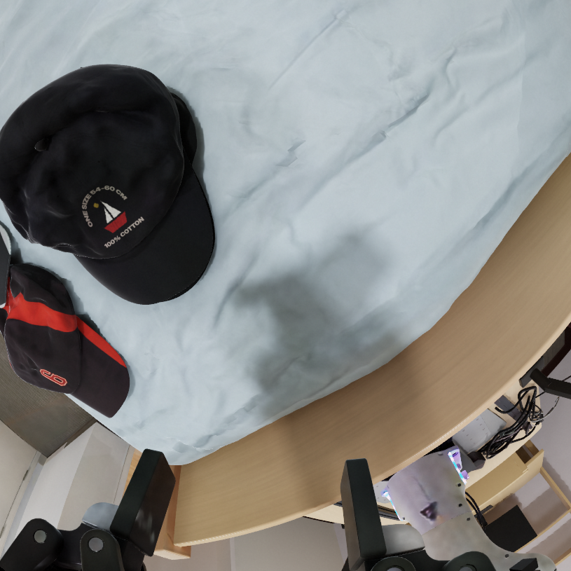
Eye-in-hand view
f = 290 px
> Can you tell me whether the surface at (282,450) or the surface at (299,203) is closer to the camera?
the surface at (299,203)
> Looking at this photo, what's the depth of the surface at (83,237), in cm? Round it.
23 cm
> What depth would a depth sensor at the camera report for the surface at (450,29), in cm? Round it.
22 cm
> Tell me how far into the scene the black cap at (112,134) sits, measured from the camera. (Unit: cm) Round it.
19 cm
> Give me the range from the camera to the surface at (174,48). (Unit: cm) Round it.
23 cm
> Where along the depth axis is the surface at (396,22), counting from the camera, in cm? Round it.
23 cm
